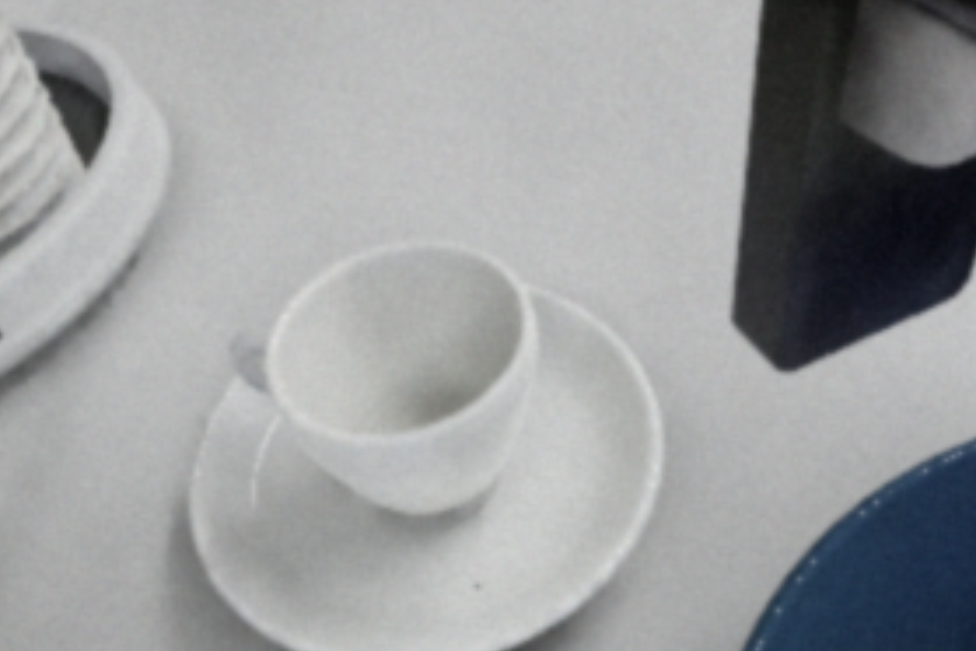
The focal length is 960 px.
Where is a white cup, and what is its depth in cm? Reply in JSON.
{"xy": [425, 362], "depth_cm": 25.9}
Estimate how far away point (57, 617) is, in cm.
25.0
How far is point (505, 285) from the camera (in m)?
0.226
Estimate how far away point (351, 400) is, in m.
0.252
